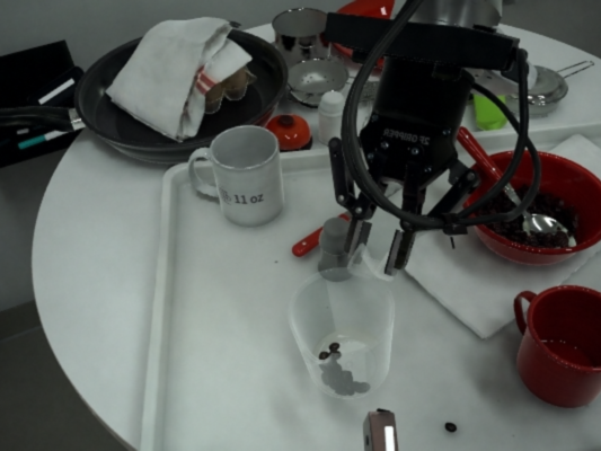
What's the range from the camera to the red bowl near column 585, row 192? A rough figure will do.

69 cm.

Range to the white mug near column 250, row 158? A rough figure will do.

76 cm.

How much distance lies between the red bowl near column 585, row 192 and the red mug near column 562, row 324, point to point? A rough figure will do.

18 cm.

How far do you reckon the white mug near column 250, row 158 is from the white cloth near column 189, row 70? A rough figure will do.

19 cm.

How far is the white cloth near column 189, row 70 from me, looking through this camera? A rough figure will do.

85 cm.

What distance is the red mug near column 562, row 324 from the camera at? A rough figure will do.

59 cm.

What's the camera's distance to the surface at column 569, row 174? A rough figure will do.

71 cm.

